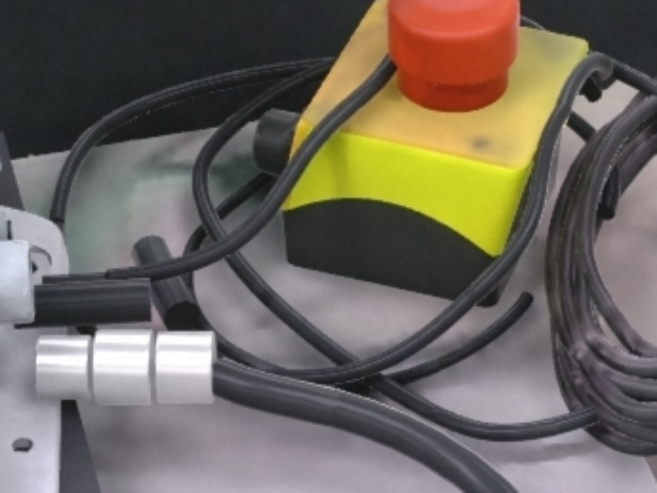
Seen from the camera, the spot at pixel (393, 58) lies at a depth of 0.817m.
Measured from the camera, the closer of the spot at pixel (39, 37) and the spot at pixel (513, 200) is the spot at pixel (513, 200).
Along the camera's viewing axis, the spot at pixel (221, 33) is 0.977m out.
The distance between the lens and the spot at pixel (50, 442) is 0.749m.
Relative to the camera, the spot at pixel (627, 78) sits at a depth of 0.867m.
The spot at pixel (450, 77) lies at roughly 0.806m from the camera.
The real-world distance between the spot at pixel (450, 77) and the spot at pixel (627, 78) is approximately 0.085m.
Straight-line distance, the spot at pixel (50, 442) to the spot at pixel (513, 200): 0.157m.
